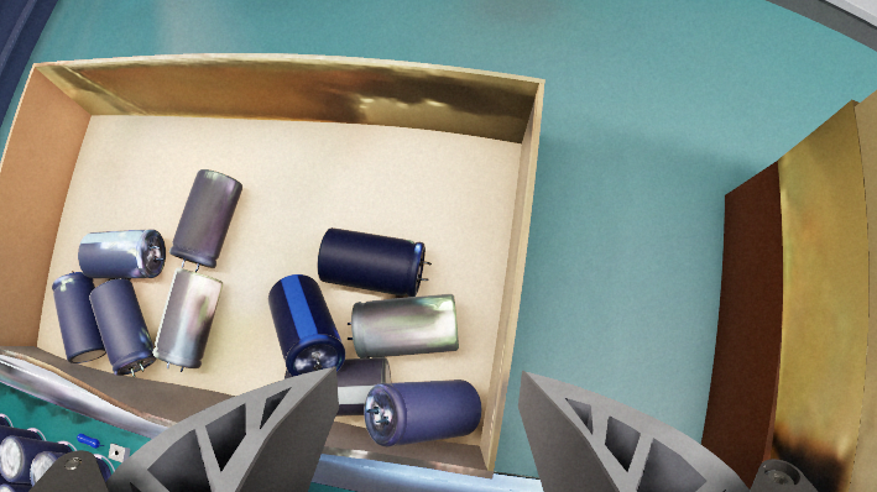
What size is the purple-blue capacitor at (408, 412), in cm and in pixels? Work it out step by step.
Physical size ≈ 6.9 cm
Endpoints: (363, 416), (481, 407)
Size in pixels = √((481 − 363)² + (416 − 407)²) = 118 px
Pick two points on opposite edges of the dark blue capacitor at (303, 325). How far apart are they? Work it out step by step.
Physical size ≈ 3.4 cm
Endpoints: (277, 333), (332, 317)
Size in pixels = √((332 − 277)² + (333 − 317)²) = 57 px
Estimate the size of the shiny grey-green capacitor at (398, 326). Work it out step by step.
Physical size ≈ 6.2 cm
Endpoints: (351, 331), (457, 321)
Size in pixels = √((457 − 351)² + (331 − 321)²) = 106 px
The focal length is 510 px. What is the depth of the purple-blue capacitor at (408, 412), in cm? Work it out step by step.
Depth = focal length × physical size / size in pixels = 510 × 6.9 / 118 = 29.8 cm
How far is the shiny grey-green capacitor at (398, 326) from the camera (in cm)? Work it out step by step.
Depth = focal length × physical size / size in pixels = 510 × 6.2 / 106 = 29.8 cm
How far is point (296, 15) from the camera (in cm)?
37.4
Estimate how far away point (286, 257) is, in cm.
34.1
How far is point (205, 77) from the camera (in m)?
0.294
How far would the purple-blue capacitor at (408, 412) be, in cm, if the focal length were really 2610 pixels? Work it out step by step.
Depth = focal length × physical size / size in pixels = 2610 × 6.9 / 118 = 152.6 cm
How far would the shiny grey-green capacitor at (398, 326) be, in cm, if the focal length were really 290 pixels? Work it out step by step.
Depth = focal length × physical size / size in pixels = 290 × 6.2 / 106 = 17.0 cm
